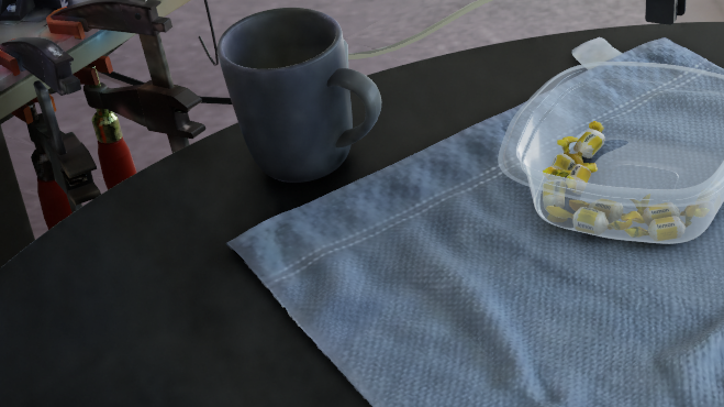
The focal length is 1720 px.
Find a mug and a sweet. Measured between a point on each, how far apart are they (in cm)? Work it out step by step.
Mug: pixel (304, 140), depth: about 124.6 cm
Sweet: pixel (593, 145), depth: about 126.5 cm
Offset in the image plane: about 20.9 cm
Depth offset = 126.5 - 124.6 = 1.9 cm
Distance = sqrt(offset in the image plane^2 + depth offset^2) = sqrt(20.9^2 + 1.9^2) = 21.0 cm
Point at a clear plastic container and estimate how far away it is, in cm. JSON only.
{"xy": [660, 164], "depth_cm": 126.0}
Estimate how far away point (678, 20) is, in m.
2.893
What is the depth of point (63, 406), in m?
1.094
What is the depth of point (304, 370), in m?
1.106
